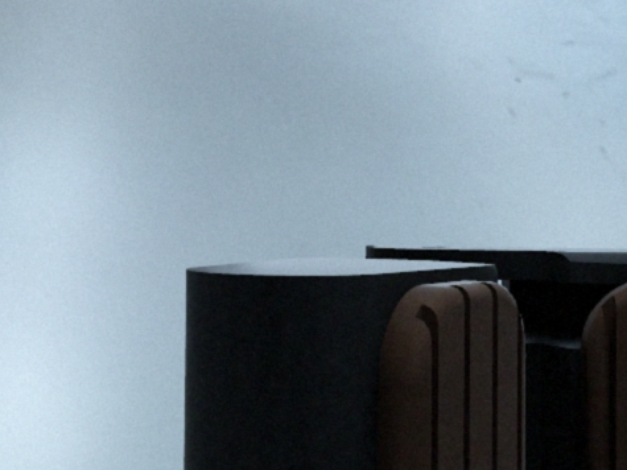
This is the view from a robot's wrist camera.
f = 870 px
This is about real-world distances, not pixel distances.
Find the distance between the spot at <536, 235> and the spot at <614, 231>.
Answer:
3.7 centimetres
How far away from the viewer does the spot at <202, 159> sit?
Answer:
31.9 centimetres
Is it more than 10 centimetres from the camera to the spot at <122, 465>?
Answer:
yep
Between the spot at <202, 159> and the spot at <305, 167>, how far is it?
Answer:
4.0 centimetres
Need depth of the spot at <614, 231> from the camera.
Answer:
35.6 centimetres
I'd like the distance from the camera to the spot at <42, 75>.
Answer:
32.8 centimetres
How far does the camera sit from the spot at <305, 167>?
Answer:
33.2 centimetres
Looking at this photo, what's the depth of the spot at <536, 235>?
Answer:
34.0 centimetres
